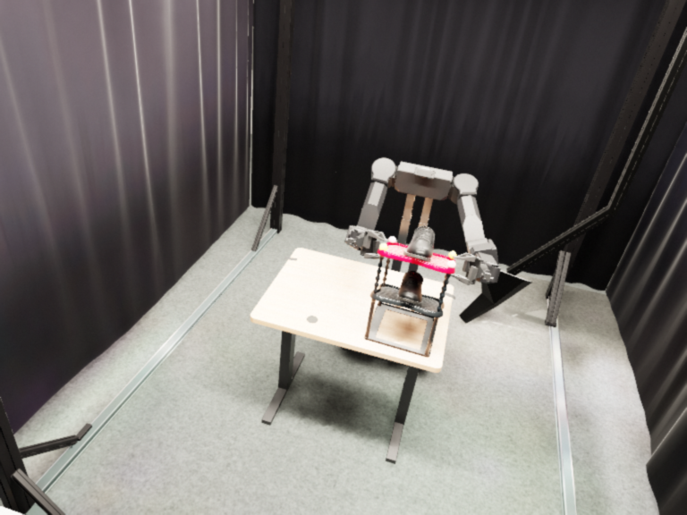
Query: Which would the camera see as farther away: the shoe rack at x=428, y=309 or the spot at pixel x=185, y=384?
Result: the spot at pixel x=185, y=384
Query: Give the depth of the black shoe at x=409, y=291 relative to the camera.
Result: 1.92 m
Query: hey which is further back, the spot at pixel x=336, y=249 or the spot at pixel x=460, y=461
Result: the spot at pixel x=336, y=249
